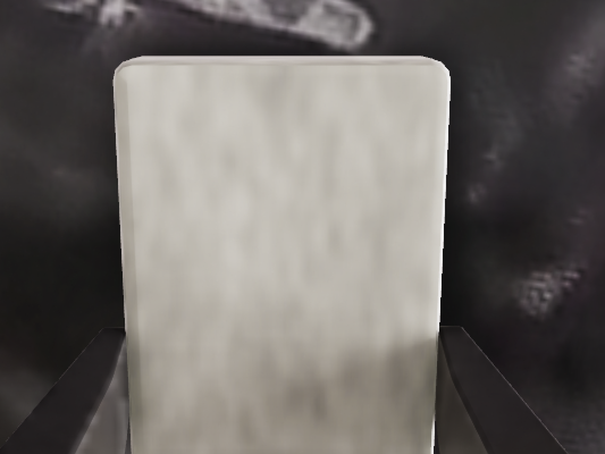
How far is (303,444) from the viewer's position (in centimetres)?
14.7

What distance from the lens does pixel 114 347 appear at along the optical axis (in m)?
0.139

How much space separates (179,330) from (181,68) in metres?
0.042

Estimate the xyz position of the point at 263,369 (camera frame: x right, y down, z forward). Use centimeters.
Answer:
(-0.6, 2.3, 14.3)

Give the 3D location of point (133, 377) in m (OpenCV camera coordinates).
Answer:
(-0.028, 0.025, 0.144)

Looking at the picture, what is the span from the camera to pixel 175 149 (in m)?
0.134

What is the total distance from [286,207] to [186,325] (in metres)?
0.025

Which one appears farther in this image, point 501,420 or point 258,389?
point 258,389

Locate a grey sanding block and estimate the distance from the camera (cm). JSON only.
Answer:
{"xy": [310, 238], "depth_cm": 13.8}

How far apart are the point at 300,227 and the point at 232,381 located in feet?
0.094

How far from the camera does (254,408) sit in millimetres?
145

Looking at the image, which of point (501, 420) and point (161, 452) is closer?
point (501, 420)

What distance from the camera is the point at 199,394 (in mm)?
144

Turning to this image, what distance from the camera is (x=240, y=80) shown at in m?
0.132

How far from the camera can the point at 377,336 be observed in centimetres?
14.2

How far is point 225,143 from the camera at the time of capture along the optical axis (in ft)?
0.440
